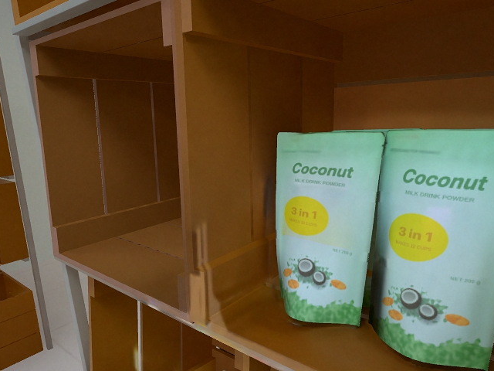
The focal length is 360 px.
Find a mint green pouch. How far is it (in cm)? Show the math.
Location: (316, 280)
Edge pixels: (325, 322), (331, 133)
Size in pixels = sqrt((331 - 325)**2 + (322 - 133)**2) = 189 px
Real size ~ 22.8 cm
Depth = focal length * real size / size in pixels = 360 * 22.8 / 189 = 43.4 cm
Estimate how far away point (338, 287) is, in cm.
41.9
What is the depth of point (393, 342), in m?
0.371
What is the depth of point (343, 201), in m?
0.420
